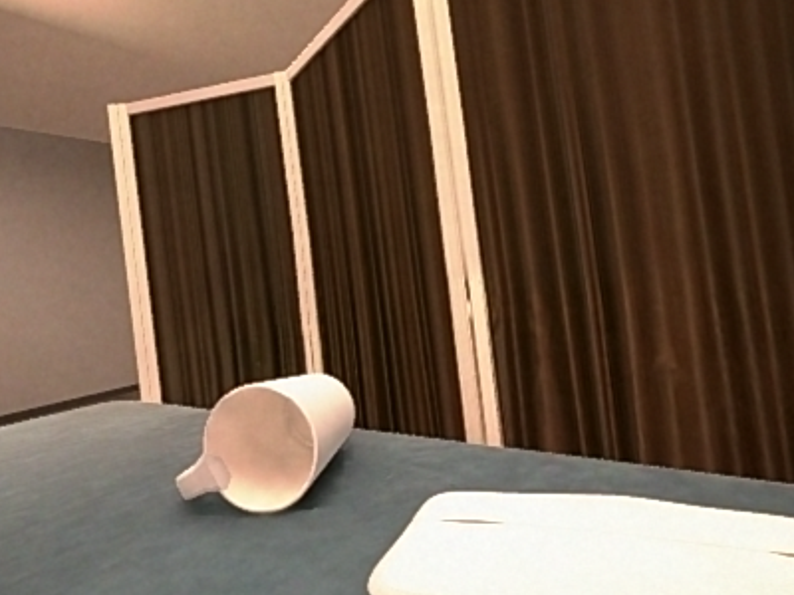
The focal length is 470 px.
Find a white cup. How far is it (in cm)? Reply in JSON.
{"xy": [280, 423], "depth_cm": 39.6}
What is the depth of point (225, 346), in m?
1.25
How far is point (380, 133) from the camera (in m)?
0.92
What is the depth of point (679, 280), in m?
0.65
